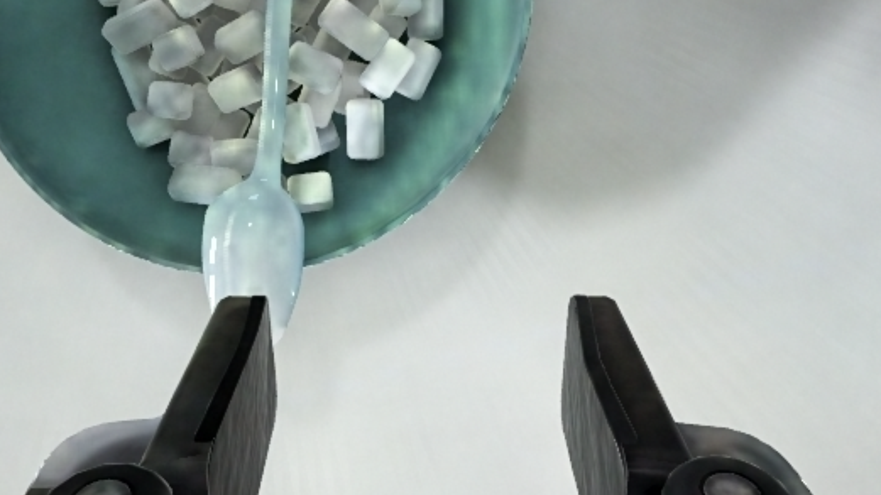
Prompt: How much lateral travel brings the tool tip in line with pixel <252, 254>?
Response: left 2 inches

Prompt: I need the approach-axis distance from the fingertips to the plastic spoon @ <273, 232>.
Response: 4 inches

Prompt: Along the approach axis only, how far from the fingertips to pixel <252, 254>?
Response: 4 inches

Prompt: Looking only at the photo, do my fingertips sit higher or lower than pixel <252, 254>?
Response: lower

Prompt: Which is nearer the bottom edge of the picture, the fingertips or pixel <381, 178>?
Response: the fingertips

